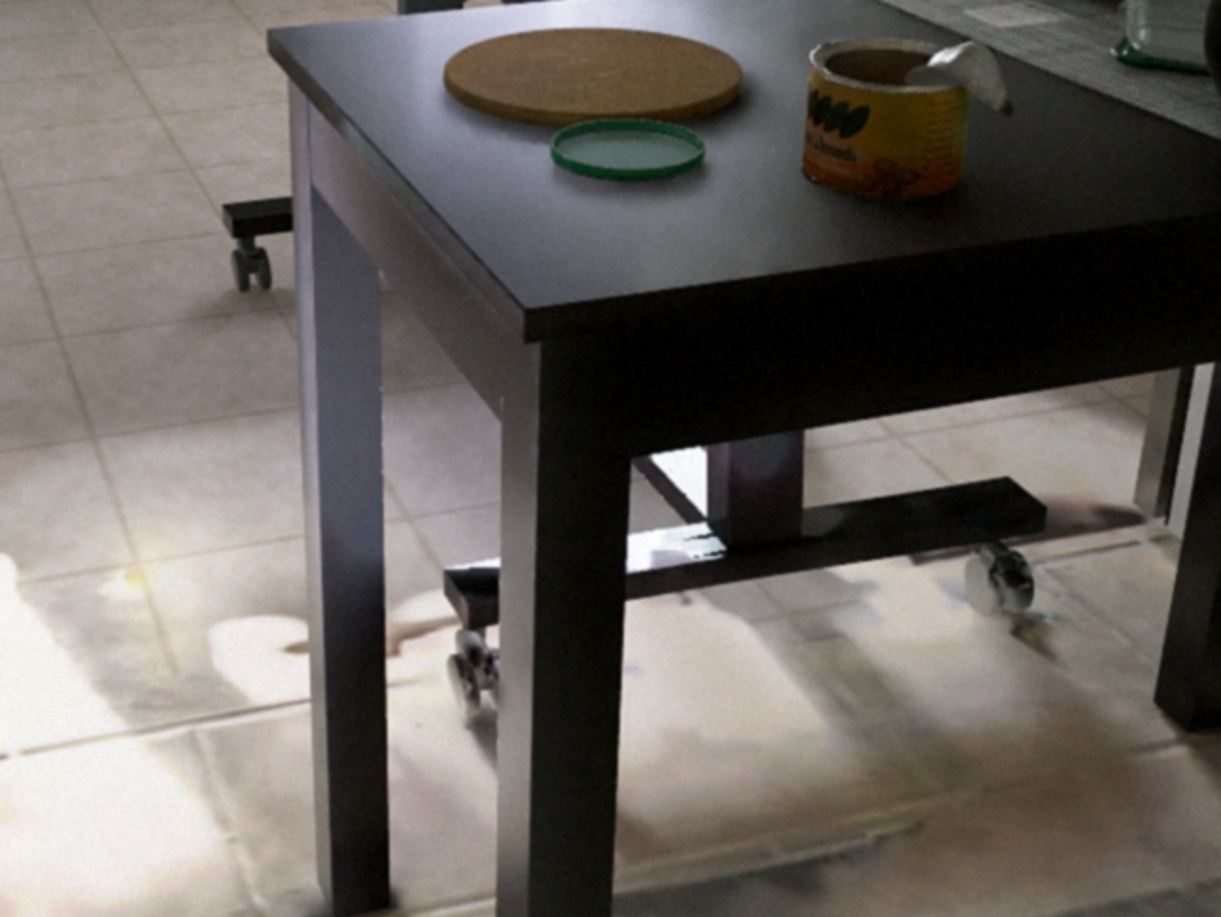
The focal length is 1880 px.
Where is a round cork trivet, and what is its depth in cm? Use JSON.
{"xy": [671, 78], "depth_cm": 114.3}
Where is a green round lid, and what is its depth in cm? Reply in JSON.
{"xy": [656, 159], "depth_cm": 103.3}
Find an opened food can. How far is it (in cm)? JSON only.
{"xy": [915, 120], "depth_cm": 95.5}
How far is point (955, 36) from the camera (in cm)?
124.5
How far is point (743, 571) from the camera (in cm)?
182.4
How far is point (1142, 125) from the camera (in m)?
1.073
